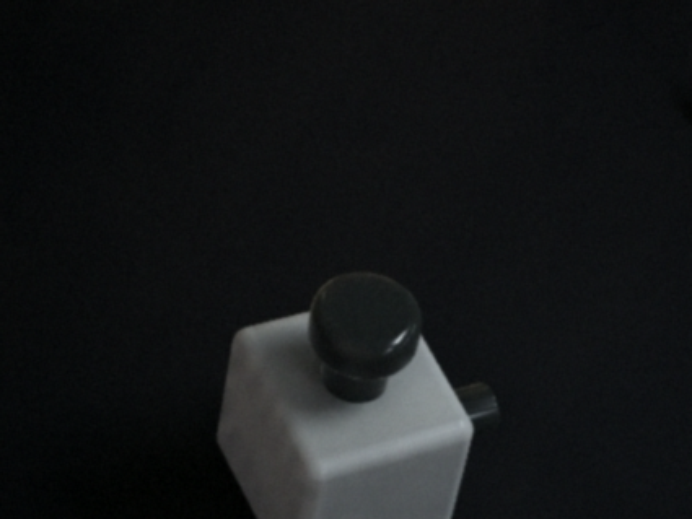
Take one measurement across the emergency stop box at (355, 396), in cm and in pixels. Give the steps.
True size ≈ 10.7 cm
Edge pixels: (223, 396), (494, 396)
Apparent size = 494 - 223 = 271 px
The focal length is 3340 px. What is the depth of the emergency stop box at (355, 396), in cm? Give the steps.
Distance from the camera = focal length × true size / apparent size = 3340 × 10.7 / 271 = 131.9 cm
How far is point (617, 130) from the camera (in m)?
1.500
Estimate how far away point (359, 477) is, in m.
1.254
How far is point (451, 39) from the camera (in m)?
1.522
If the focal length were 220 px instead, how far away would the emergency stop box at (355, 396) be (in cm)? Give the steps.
Distance from the camera = focal length × true size / apparent size = 220 × 10.7 / 271 = 8.7 cm
